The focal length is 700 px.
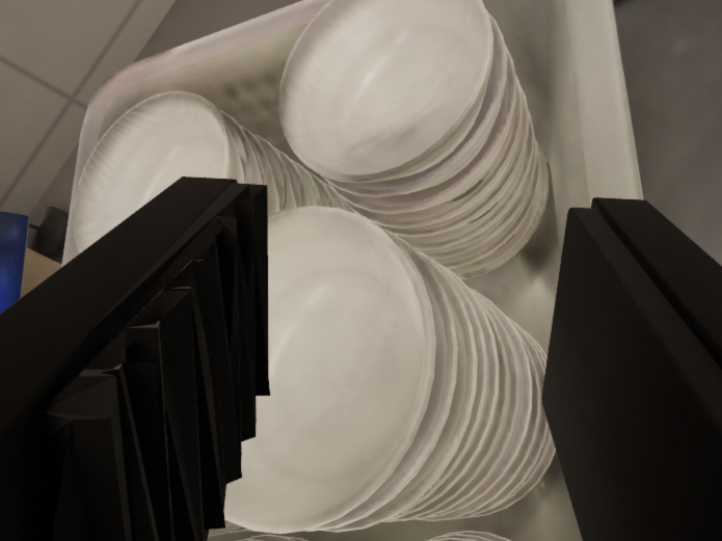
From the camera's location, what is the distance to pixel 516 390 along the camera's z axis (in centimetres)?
19.1

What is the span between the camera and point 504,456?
20.6 centimetres

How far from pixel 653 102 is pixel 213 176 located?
0.633 feet

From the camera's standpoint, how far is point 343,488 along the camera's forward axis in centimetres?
15.6

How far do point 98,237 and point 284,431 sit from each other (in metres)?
0.134

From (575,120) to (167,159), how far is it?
16.0 centimetres

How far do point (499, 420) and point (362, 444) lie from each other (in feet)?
0.127

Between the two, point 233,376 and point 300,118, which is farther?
point 300,118

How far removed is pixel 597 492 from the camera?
0.063m

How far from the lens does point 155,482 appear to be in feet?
0.168

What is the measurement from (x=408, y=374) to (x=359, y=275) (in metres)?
0.029

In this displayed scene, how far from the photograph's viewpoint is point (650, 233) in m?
0.068

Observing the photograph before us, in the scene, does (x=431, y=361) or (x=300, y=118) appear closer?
(x=431, y=361)

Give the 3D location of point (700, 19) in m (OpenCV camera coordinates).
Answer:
(0.152, -0.113, 0.300)

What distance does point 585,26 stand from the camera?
0.702ft

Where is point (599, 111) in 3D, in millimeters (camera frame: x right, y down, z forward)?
(72, -48, 204)

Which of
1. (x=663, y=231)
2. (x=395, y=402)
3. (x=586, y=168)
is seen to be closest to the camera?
(x=663, y=231)

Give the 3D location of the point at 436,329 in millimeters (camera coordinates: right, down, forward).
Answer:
(19, 14, 169)

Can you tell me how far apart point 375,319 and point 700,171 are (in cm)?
18.3

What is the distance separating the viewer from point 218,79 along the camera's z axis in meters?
0.306

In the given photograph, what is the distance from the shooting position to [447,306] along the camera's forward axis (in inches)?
6.06

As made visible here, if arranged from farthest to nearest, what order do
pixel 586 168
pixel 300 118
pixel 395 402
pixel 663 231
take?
pixel 300 118 > pixel 586 168 > pixel 395 402 > pixel 663 231

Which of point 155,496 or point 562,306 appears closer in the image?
point 155,496
